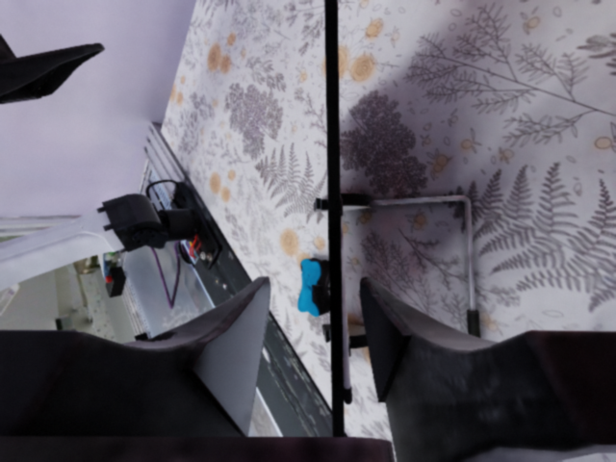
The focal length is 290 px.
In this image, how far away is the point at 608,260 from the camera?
0.207 m

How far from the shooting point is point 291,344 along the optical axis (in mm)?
434

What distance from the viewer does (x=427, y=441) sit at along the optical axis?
72 mm

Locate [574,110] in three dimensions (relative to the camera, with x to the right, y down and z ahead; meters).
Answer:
(0.198, -0.090, 0.213)

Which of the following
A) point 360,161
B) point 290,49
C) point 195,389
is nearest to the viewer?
point 195,389

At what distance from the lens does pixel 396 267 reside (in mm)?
315

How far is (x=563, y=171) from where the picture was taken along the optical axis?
22.0 cm

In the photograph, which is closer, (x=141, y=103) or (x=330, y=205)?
(x=330, y=205)

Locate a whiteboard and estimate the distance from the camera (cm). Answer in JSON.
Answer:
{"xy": [335, 170], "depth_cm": 12.9}

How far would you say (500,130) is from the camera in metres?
0.244

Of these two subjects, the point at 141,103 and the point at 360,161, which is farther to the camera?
the point at 141,103

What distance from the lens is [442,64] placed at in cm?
26.9

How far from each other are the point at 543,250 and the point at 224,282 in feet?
1.541

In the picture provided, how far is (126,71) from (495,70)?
67.9 centimetres

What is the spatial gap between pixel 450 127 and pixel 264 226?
29.1cm

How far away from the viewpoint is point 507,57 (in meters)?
0.237

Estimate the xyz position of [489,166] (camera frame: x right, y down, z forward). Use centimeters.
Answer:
(15.9, -5.6, 25.1)

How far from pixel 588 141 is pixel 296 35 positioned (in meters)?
0.341
